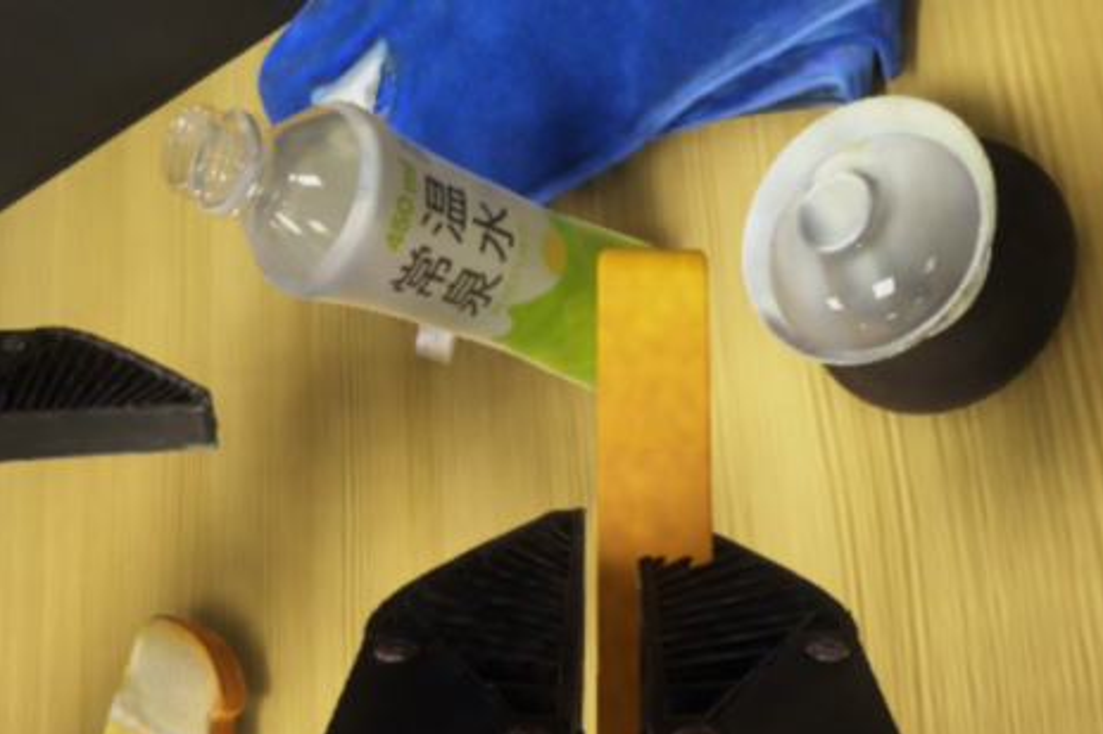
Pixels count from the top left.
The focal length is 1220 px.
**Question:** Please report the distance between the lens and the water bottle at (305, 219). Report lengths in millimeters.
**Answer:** 362mm.

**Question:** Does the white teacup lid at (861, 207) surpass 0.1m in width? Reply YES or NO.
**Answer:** NO.

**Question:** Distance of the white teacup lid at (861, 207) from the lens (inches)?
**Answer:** 14.6in.

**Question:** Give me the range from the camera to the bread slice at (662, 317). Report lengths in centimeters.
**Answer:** 16.7cm.

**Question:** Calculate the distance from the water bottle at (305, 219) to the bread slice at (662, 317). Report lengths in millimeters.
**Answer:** 223mm.

